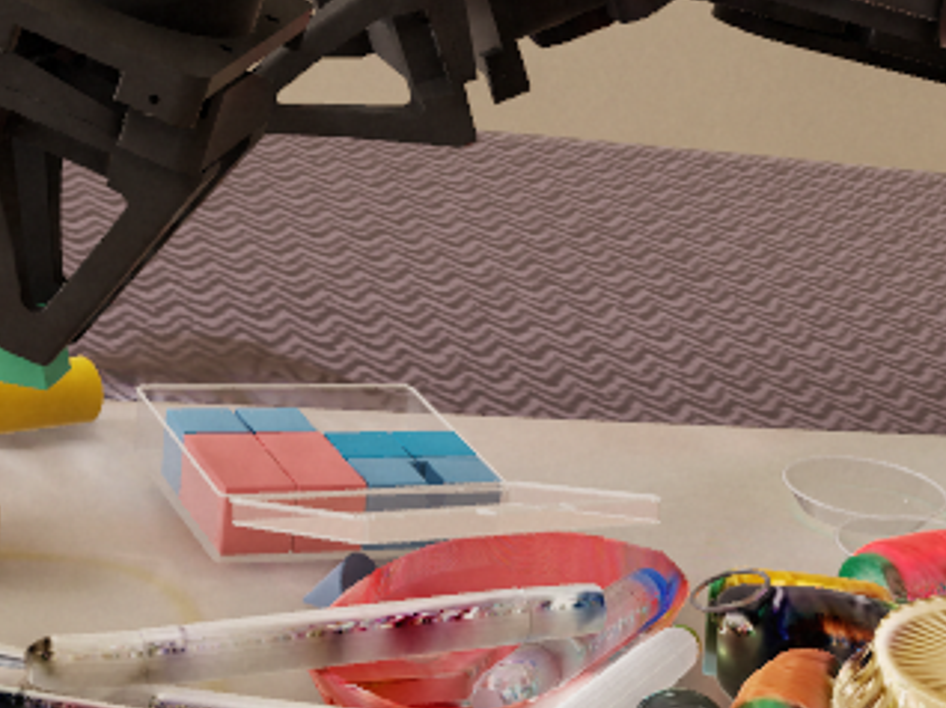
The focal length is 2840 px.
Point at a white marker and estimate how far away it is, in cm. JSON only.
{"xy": [260, 649], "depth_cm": 67.6}
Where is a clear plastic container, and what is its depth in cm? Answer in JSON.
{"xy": [477, 513], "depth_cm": 70.2}
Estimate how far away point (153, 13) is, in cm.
68.6
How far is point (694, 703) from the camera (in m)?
0.681
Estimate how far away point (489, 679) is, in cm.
69.7
